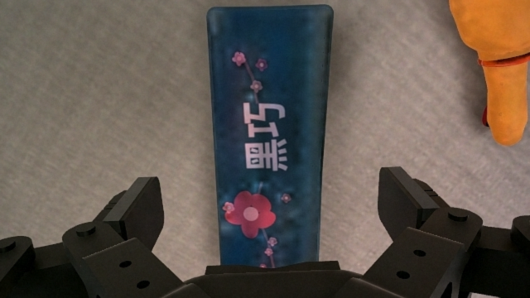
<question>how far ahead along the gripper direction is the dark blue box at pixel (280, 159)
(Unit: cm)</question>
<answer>Something like 3.3 centimeters.</answer>
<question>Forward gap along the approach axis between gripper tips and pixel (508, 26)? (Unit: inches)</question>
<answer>About 1.4 inches.</answer>
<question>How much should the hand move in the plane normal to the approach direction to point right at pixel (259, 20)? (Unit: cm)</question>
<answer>Move the gripper 0.4 centimeters left and 6.5 centimeters up.</answer>
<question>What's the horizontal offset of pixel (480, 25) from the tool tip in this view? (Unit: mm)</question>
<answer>99 millimeters right to line up with pixel (480, 25).</answer>
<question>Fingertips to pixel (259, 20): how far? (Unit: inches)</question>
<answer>2.9 inches, roughly.</answer>
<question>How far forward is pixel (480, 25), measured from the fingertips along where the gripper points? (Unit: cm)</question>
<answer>I'd say 4.3 centimeters.</answer>
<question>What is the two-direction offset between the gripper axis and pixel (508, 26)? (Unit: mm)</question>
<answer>To line the gripper up with pixel (508, 26) in its own frame, it should move 107 millimeters right and 63 millimeters up.</answer>
